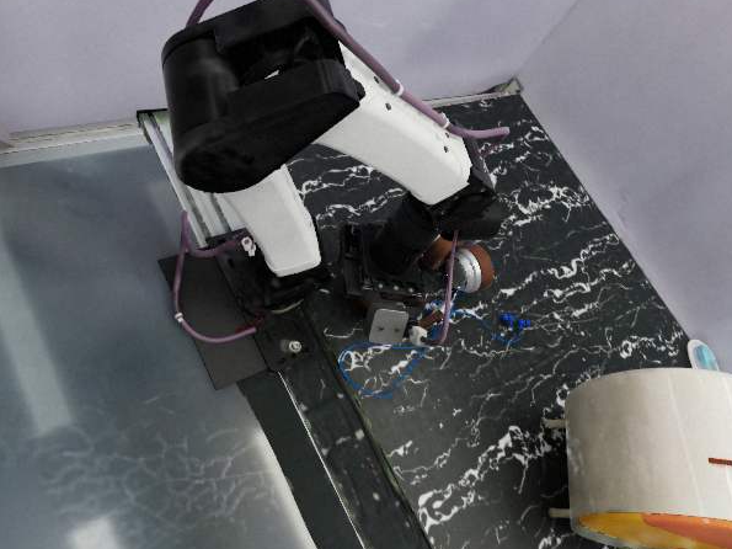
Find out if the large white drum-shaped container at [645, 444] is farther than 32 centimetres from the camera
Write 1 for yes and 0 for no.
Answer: 1
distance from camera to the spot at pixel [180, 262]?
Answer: The spot at pixel [180, 262] sits about 61.3 centimetres away.
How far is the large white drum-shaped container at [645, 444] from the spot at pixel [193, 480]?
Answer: That's roughly 49.9 centimetres.
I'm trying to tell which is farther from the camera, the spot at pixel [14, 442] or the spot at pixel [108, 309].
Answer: The spot at pixel [108, 309] is further away.
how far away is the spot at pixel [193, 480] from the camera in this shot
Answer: About 54.7 centimetres.
